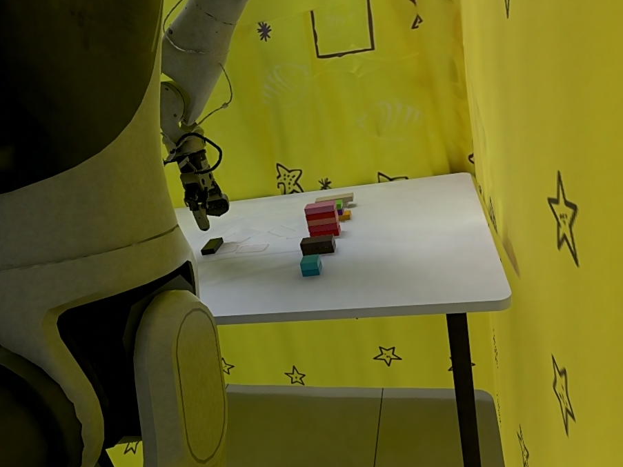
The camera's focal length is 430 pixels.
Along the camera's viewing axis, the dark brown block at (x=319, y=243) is 76.8 centimetres out.
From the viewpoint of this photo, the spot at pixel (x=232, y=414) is 150.6 centimetres away.
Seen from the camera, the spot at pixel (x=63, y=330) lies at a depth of 38.0 centimetres.
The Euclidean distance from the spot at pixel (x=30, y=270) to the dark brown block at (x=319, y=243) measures 47.9 centimetres.
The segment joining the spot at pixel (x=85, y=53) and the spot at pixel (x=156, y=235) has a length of 17.4 centimetres.
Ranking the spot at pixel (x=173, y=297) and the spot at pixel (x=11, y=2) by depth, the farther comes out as the spot at pixel (x=173, y=297).
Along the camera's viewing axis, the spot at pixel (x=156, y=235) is 43.4 centimetres out.
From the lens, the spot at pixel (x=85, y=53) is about 35.4 centimetres away.
